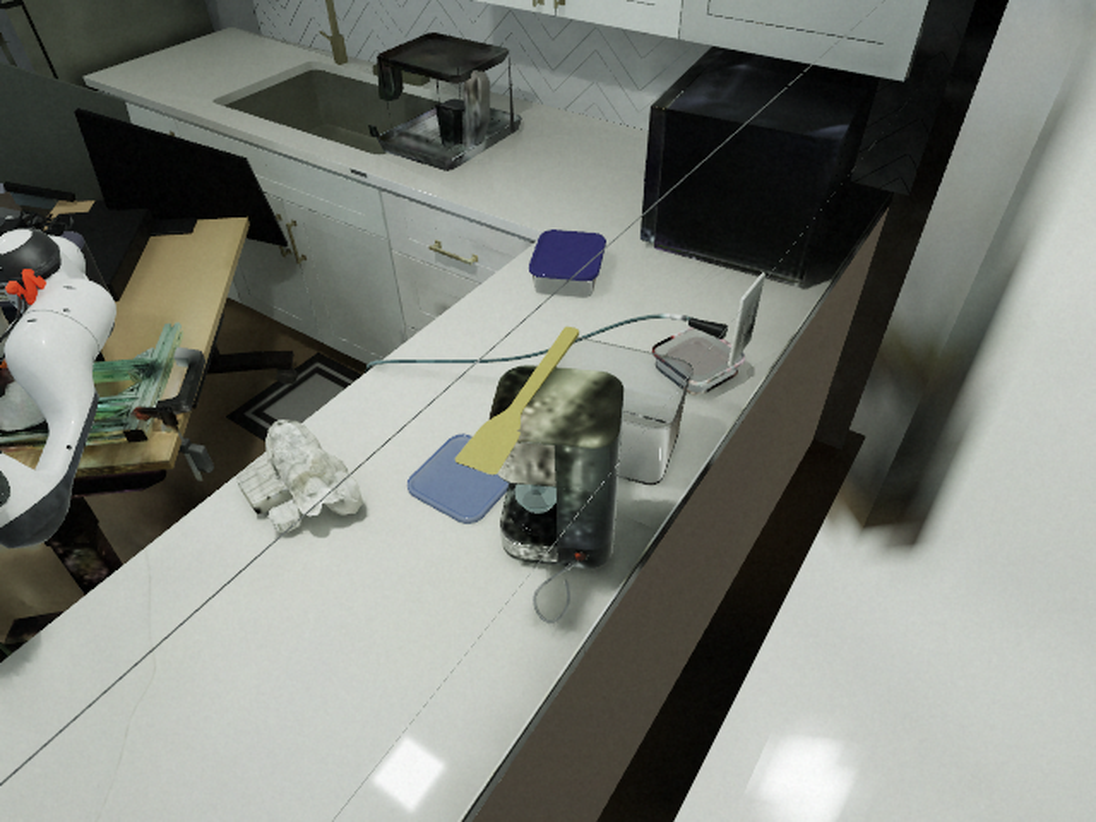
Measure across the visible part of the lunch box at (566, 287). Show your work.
Real size: about 12.5 cm
Opposite edges: (534, 285), (594, 289)
Size in the image = sqrt((594 - 534)^2 + (289 - 285)^2) = 60 px
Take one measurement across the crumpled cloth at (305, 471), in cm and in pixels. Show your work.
Real size: about 18.3 cm
Opposite edges: (267, 434), (349, 513)
Size in the image = sqrt((349 - 267)^2 + (513 - 434)^2) = 114 px
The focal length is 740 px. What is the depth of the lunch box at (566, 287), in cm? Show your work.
Depth = focal length * real size / size in the image = 740 * 12.5 / 60 = 154.2 cm
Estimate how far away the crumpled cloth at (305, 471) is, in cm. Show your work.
Depth = focal length * real size / size in the image = 740 * 18.3 / 114 = 118.8 cm
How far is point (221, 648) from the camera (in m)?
1.00
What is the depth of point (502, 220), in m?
1.82
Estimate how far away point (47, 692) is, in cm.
95.9
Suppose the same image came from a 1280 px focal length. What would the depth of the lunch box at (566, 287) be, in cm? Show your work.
Depth = focal length * real size / size in the image = 1280 * 12.5 / 60 = 266.7 cm
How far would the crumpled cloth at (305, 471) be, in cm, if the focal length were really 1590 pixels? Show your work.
Depth = focal length * real size / size in the image = 1590 * 18.3 / 114 = 255.2 cm
